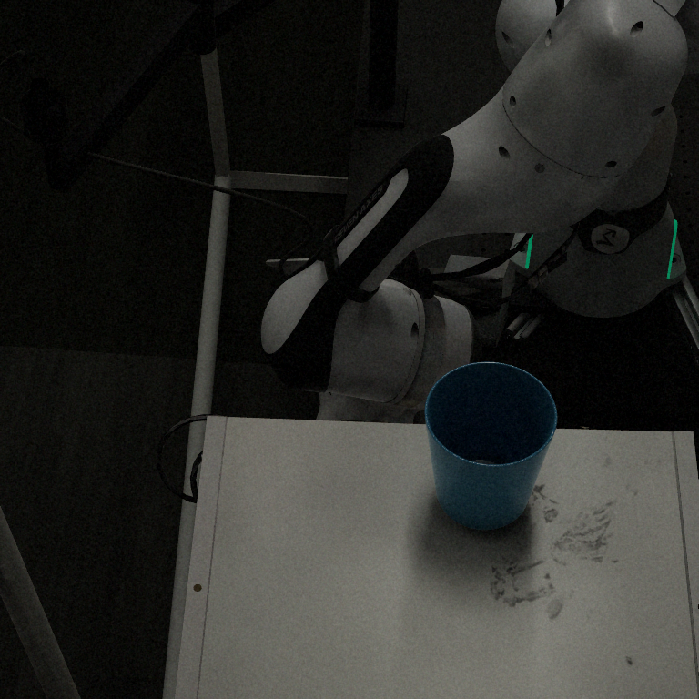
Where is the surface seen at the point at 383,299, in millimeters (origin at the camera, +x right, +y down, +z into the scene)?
(27, -40, 1349)

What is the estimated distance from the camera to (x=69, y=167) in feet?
4.891

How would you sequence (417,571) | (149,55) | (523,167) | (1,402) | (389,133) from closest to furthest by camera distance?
(417,571) → (523,167) → (149,55) → (389,133) → (1,402)

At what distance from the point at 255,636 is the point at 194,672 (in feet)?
0.136

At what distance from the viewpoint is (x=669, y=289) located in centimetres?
178.5

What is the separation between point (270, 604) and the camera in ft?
3.281

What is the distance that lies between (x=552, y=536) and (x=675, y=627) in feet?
0.304

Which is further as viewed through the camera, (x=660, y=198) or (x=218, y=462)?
(x=660, y=198)

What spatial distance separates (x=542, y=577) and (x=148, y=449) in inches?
72.84

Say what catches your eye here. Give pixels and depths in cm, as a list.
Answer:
- blue cup (508, 423): 103.9 cm

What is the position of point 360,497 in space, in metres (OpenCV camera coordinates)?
(0.007, 0.092, 1.050)

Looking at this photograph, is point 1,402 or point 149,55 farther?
point 1,402

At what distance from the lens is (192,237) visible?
3.118 meters

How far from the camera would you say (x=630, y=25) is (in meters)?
1.139

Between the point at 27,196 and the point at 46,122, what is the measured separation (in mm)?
1804

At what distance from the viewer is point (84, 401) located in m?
2.871

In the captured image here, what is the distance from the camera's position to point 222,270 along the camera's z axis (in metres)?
3.029

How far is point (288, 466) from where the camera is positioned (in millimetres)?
1064
